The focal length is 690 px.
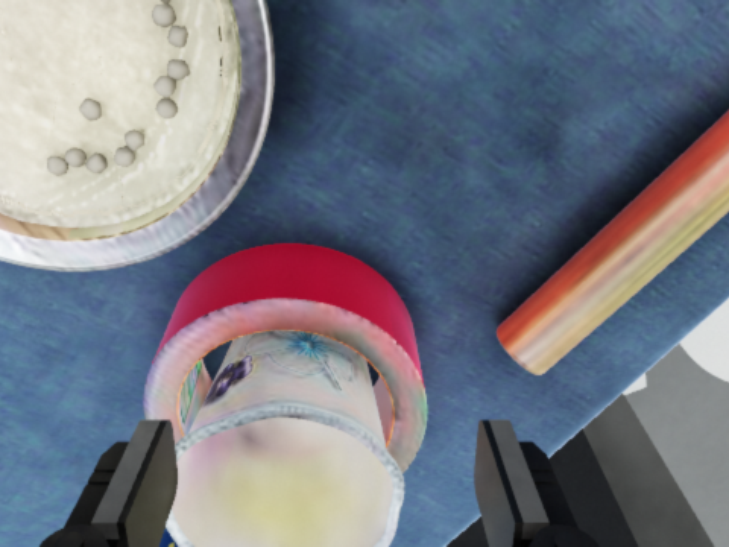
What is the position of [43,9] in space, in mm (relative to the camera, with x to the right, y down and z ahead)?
(-97, -79, 206)

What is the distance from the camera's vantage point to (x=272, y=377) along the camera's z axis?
215 millimetres

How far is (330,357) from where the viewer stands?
0.767 ft

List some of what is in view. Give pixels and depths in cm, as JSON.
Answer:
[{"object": "metal bowl", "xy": [146, 224], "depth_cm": 21.6}, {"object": "red tape roll", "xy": [331, 281], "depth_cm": 24.1}]

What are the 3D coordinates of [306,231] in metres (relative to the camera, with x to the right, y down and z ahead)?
(-0.022, -0.016, 0.261)

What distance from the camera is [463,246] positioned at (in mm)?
266

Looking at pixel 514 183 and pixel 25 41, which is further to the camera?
pixel 514 183

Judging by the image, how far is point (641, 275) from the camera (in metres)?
0.247

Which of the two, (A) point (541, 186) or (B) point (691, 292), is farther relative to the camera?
(B) point (691, 292)

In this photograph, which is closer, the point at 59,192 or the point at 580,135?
the point at 59,192

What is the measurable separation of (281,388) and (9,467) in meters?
0.178

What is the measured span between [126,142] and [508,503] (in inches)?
6.14

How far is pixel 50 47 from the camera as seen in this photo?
211mm

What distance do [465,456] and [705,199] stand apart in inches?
5.94

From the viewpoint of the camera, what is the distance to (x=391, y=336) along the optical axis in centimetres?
23.3

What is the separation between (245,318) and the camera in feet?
0.744

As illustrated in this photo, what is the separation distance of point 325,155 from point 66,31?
9.2 cm

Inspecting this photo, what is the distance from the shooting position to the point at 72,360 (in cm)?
28.4
